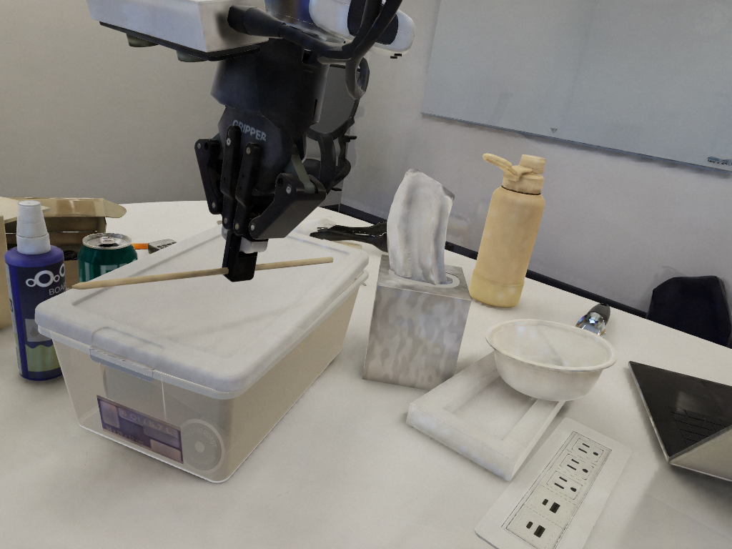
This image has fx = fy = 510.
the depth at the spot at (33, 535) (inches)?
Answer:
Approximately 15.1 inches.
How far does the white power strip @ (540, 514) sit from the white bowl @ (562, 364) (inches)?
Answer:
Approximately 10.1 inches.
Kindly provide the distance between the grey tissue box @ (397, 344) and the bottle cap @ (34, 223). Use inches.
Answer:
Approximately 15.8 inches.
depth of the spot at (6, 443)
Use inches.
Answer:
Approximately 18.2 inches.
For this image, determine the depth of the wooden chopstick @ (101, 282). Use inches.
Answer:
Approximately 12.7 inches.
am i right that the spot at (135, 314) is further from camera than the white bowl @ (562, 364)
True or false?
Answer:
False.
Using depth, how far is the white tray @ (465, 424) from the wooden chopstick @ (101, 282) (inches)?
Answer:
Approximately 14.9 inches.
I'd like the distance from the camera to the bottle cap @ (34, 223). Use inches.
Answer:
Approximately 19.5 inches.
